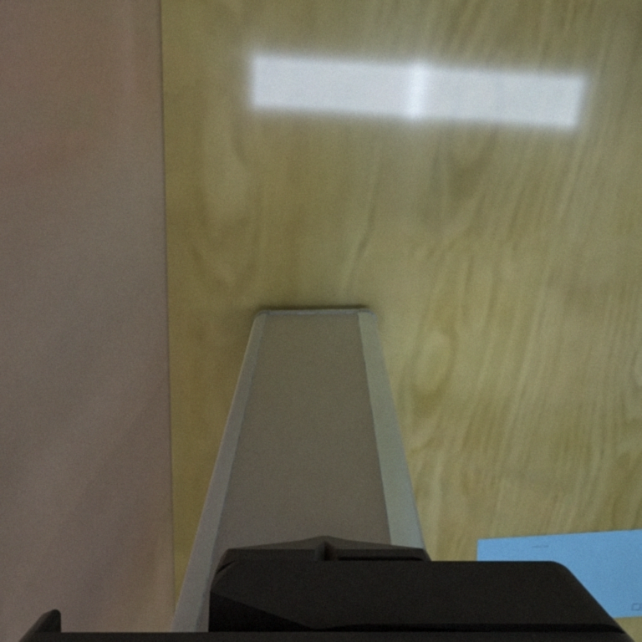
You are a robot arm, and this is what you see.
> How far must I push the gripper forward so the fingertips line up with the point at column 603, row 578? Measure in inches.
Estimated 12.5 inches.
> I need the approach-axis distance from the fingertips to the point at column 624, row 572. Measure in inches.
Roughly 12.4 inches ahead of the tips.
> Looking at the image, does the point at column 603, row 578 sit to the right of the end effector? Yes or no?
yes
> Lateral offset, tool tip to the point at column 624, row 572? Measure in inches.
About 10.5 inches right, I think.
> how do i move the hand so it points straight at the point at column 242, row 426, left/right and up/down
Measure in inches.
1.5 inches left and 0.9 inches up.
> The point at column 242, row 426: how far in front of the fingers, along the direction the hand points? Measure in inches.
3.3 inches along the approach axis.
